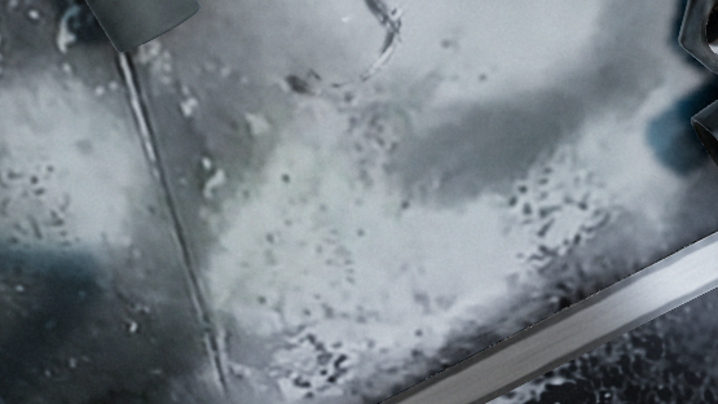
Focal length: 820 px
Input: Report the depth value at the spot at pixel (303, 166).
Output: 8.8 inches
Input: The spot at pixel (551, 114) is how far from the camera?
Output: 8.7 inches
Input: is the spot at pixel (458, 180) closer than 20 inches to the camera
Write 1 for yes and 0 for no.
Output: 1
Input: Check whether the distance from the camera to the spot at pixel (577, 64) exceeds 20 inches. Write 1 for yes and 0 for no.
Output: 0
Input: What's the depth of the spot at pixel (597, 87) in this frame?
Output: 8.6 inches
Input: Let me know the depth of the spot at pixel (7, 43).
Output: 8.2 inches
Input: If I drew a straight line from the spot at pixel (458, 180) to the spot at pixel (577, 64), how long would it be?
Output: 1.8 inches
